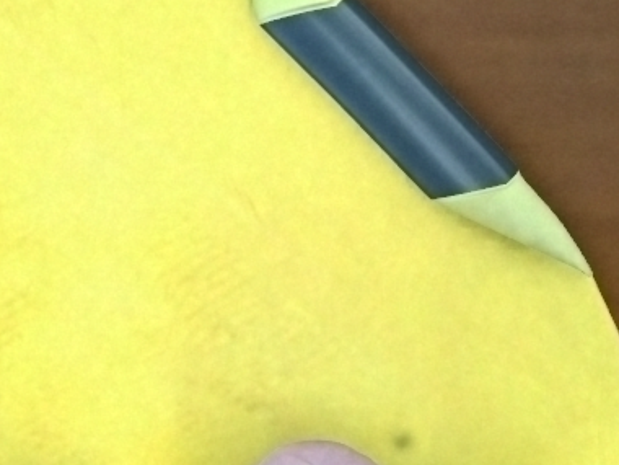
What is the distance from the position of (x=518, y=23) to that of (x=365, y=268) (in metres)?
0.056

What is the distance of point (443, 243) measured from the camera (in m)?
0.159

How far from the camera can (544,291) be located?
0.159m

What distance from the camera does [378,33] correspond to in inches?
5.85

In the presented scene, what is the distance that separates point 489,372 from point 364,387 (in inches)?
1.00

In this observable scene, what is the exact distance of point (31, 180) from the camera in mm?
157

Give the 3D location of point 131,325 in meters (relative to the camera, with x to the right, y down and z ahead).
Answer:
(-0.036, 0.019, 0.159)

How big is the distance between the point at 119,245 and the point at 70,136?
2.3 cm

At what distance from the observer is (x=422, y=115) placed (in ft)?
0.491

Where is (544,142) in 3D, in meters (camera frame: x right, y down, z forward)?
(0.046, -0.017, 0.159)

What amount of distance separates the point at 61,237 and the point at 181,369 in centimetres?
3.6

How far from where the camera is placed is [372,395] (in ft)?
0.529

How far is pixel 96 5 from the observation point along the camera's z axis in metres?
0.154

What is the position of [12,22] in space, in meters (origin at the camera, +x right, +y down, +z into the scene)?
(-0.057, -0.040, 0.154)

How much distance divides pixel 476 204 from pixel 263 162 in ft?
0.137

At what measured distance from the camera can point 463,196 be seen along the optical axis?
153 mm

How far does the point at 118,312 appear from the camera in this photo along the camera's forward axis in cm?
15.9
